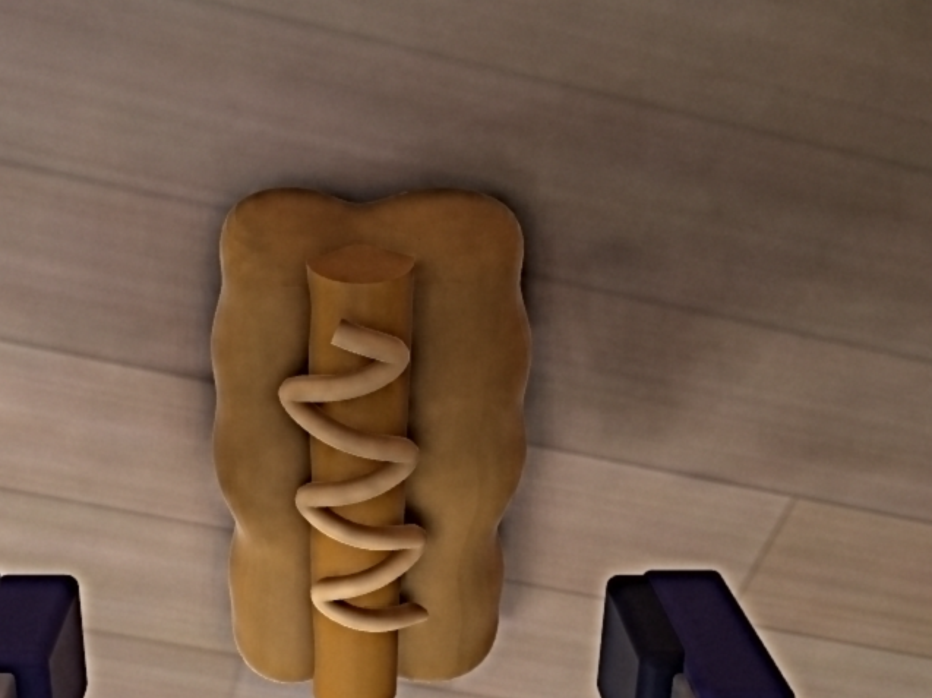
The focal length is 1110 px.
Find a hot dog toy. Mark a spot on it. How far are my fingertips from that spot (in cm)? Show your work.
Where the fingertips would meet: at (342, 628), depth: about 16.9 cm
Hot dog toy: at (340, 568), depth: about 18.4 cm
Ahead = object depth - fingertip depth = 18.4 - 16.9 = 1.5 cm
Right of the fingertips: about 0.0 cm
Down from the fingertips: about -0.6 cm
Straight-line distance = sqrt(ahead^2 + right^2 + down^2) = sqrt(1.5^2 + 0.0^2 + (-0.6)^2) = 1.6 cm
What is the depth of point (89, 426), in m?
0.20
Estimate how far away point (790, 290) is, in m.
0.19
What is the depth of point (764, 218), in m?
0.18
